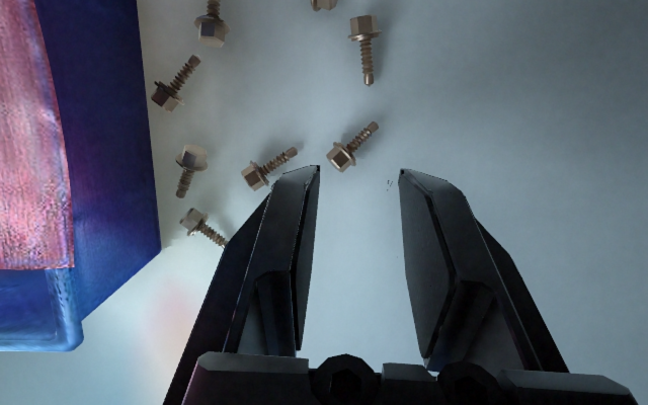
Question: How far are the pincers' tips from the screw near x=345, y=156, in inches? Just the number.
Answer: 0.5

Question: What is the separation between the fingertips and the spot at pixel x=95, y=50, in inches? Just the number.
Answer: 3.2

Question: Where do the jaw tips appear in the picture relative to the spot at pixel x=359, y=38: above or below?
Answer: below

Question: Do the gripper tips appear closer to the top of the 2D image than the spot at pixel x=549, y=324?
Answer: yes

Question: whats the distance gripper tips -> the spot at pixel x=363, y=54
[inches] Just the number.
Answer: 1.6

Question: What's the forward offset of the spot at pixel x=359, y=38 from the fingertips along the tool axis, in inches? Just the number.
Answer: 1.0

